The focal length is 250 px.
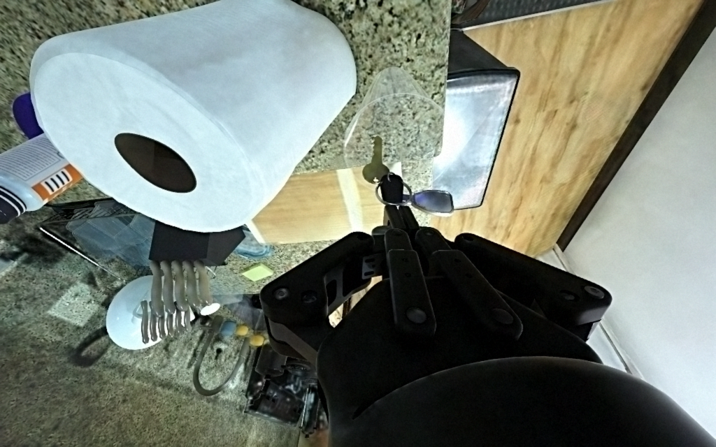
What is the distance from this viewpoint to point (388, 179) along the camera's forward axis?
0.190m

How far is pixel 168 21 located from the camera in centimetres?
16.1

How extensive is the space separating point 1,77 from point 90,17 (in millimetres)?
234

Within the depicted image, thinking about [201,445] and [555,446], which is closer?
[555,446]

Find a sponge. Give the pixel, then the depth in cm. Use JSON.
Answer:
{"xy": [261, 271], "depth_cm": 96.9}

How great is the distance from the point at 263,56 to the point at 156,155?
11.3cm

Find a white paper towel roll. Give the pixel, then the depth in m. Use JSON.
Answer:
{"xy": [233, 139], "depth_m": 0.152}

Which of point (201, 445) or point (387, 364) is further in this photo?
point (201, 445)

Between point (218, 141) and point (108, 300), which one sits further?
point (108, 300)

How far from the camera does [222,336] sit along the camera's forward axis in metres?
1.454

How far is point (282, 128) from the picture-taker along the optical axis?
7.83 inches

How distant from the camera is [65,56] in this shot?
124mm

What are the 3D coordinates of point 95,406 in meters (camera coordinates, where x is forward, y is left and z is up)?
(0.853, 0.909, -0.633)

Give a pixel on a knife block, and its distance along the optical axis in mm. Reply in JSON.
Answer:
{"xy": [202, 244], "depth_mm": 635}

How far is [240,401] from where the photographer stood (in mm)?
1565

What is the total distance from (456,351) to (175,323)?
718mm

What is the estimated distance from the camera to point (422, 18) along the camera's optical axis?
0.319 metres

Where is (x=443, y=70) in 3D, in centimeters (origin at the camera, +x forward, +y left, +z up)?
(36.1, -12.5, 22.5)

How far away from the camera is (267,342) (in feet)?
5.077

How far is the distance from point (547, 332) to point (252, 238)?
87.4cm

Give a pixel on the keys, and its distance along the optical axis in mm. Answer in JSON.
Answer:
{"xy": [391, 194], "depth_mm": 185}
